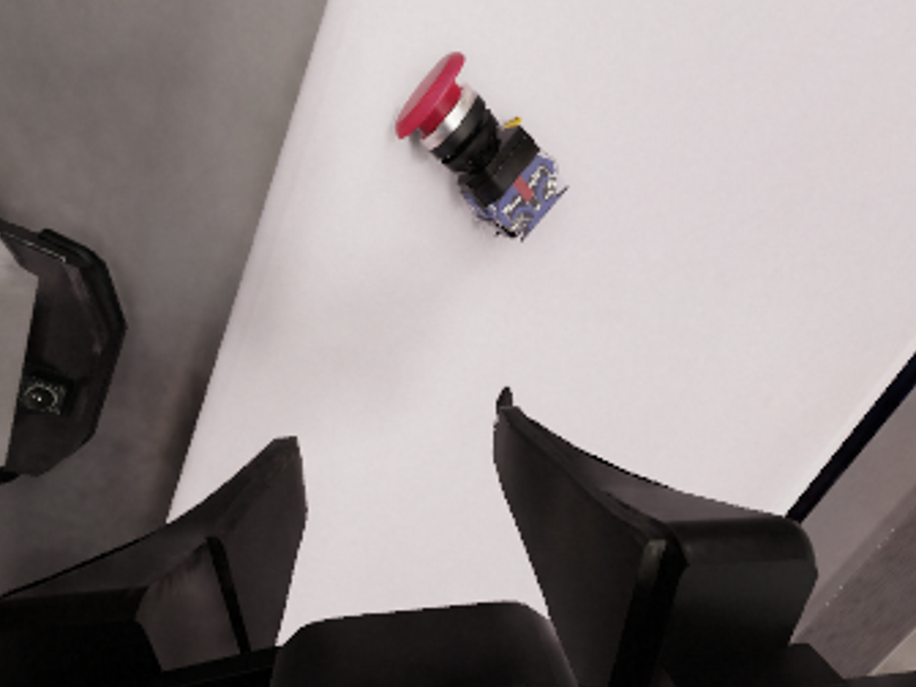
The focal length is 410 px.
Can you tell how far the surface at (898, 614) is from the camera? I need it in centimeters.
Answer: 28.4
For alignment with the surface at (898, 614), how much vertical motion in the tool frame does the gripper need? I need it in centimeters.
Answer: down by 19.8
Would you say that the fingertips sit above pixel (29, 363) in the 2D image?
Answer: no
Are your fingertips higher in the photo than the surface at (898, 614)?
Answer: yes
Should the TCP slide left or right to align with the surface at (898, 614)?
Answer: right
